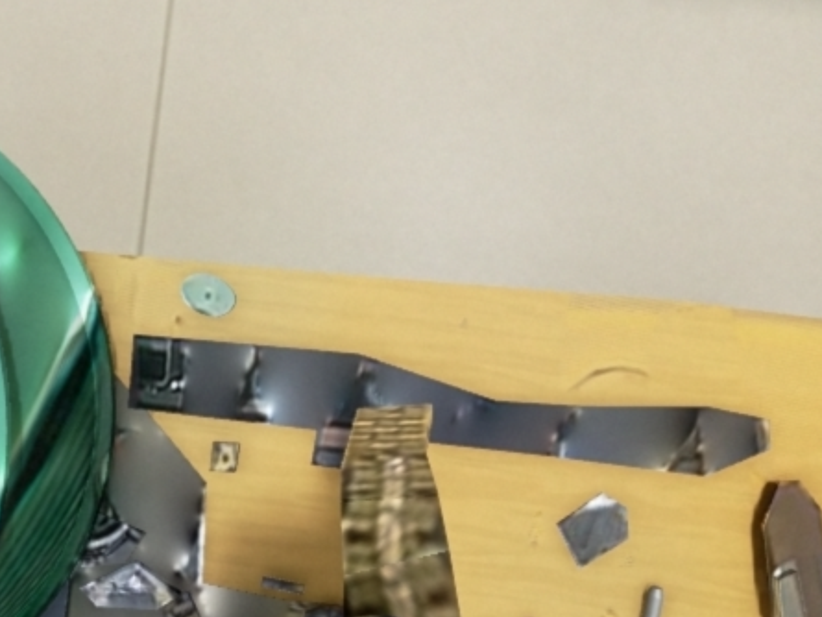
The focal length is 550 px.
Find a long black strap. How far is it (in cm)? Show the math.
Location: (194, 372)
Opposite edges: (129, 389), (763, 452)
Size in the image = sqrt((763 - 129)**2 + (452 - 389)**2) = 637 px
Real size ~ 24.6 cm
Depth = focal length * real size / size in the image = 550 * 24.6 / 637 = 21.2 cm
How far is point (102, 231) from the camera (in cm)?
47.6
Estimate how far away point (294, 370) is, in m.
0.216
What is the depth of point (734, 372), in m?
0.213
